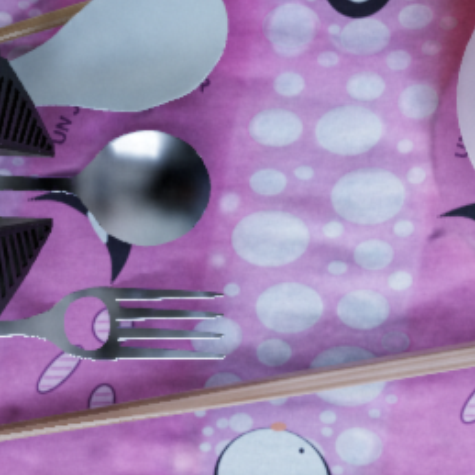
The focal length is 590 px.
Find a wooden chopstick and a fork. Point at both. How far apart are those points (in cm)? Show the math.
Wooden chopstick: pixel (213, 395), depth ≈ 20.0 cm
Fork: pixel (109, 296), depth ≈ 21.1 cm
Gap in the image plane ≈ 4.9 cm
Depth gap = 21.1 - 20.0 = 1.1 cm
Total distance = sqrt(gap in the image plane^2 + depth gap^2) = sqrt(4.9^2 + 1.1^2) = 5.0 cm
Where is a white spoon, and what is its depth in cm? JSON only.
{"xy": [112, 70], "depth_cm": 21.4}
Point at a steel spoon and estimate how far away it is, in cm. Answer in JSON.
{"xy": [129, 184], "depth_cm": 21.1}
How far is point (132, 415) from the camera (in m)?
0.202
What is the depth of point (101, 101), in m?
0.206
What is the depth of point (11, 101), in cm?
17.1
